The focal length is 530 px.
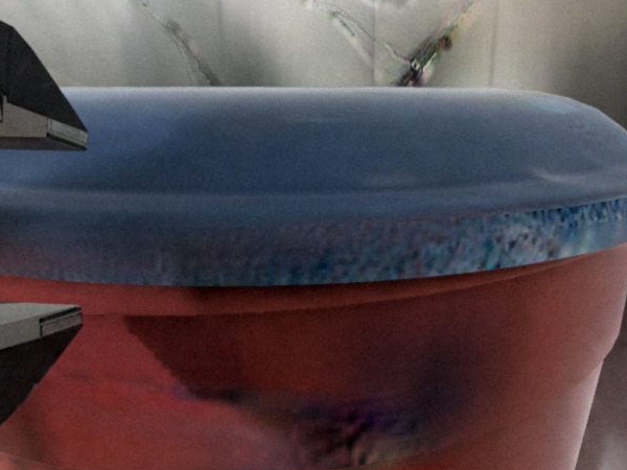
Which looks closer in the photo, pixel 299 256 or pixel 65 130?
pixel 65 130

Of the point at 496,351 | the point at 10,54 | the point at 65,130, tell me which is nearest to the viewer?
the point at 10,54

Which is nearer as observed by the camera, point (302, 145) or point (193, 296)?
point (193, 296)

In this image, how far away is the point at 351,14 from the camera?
0.784m

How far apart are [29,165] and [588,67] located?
0.521 m

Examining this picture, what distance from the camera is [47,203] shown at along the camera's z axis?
0.621ft

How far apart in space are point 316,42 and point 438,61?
0.179 m

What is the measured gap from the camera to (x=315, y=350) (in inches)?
7.93

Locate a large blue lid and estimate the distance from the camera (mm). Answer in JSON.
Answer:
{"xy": [554, 189], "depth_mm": 212}

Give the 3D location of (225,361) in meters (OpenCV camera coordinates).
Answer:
(-0.033, 0.047, 0.200)

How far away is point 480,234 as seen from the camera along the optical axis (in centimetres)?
18.8

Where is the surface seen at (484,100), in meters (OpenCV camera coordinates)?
(0.086, -0.067, 0.265)

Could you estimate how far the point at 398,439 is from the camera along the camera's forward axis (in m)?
0.224

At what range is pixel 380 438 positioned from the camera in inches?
8.71

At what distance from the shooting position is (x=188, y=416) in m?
0.209

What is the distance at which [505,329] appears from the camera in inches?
8.88

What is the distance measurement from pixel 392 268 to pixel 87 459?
0.152 meters
